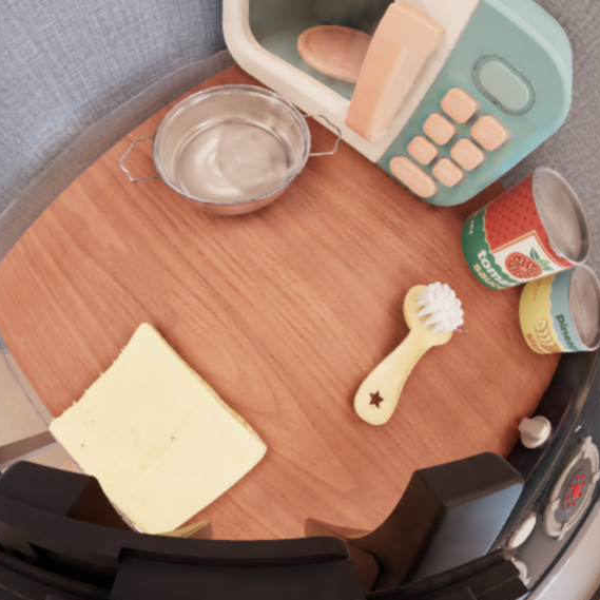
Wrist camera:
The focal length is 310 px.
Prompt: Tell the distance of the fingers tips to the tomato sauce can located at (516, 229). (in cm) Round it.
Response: ~22 centimeters

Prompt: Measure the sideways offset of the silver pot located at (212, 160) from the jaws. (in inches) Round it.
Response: left: 1 inch

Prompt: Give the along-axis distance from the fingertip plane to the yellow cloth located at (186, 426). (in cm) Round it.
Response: ~5 centimeters

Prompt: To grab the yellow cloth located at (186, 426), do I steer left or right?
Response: left

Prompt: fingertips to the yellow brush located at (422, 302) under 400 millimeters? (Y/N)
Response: Y

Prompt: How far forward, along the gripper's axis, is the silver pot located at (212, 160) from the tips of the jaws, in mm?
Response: ~112 millimeters

